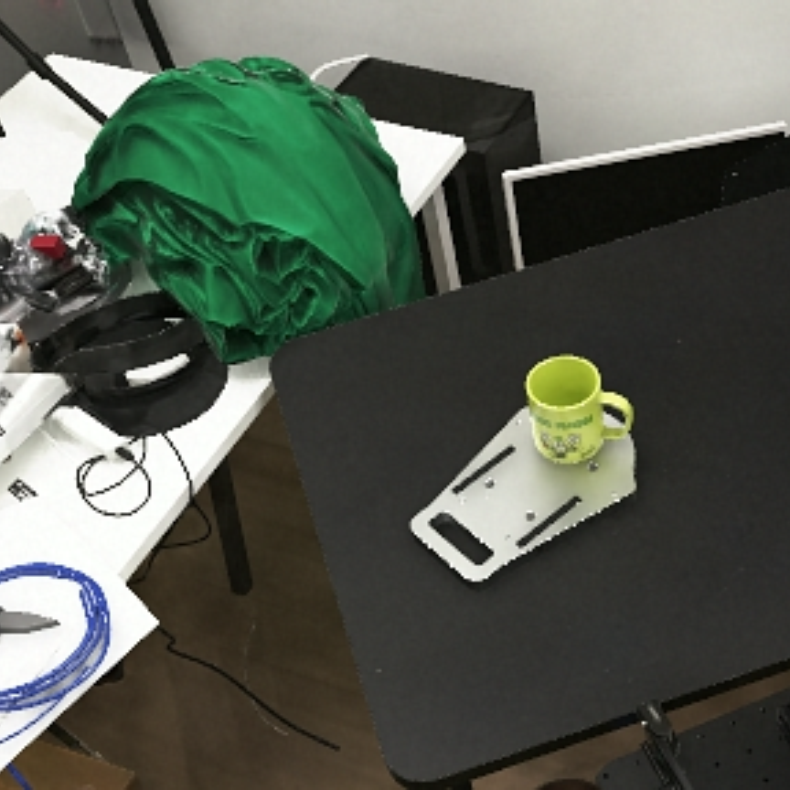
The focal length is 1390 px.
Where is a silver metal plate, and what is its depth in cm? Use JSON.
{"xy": [519, 508], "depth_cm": 159.9}
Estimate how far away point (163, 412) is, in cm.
184.6
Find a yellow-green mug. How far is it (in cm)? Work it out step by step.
Pixel: (571, 382)
Edge pixels: (550, 359), (597, 452)
Size in the image = √((597 − 550)² + (452 − 359)²) = 104 px
Real size ≈ 12.1 cm
Distance from the camera = focal length × real size ÷ size in the image = 1390 × 12.1 ÷ 104 = 161.7 cm
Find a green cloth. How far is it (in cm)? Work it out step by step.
Pixel: (231, 152)
Edge pixels: (110, 252), (386, 150)
Size in the image = √((386 − 110)² + (252 − 150)²) = 294 px
Real size ≈ 42.5 cm
Distance from the camera = focal length × real size ÷ size in the image = 1390 × 42.5 ÷ 294 = 200.9 cm
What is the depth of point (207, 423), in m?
1.825
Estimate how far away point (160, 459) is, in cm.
179.2
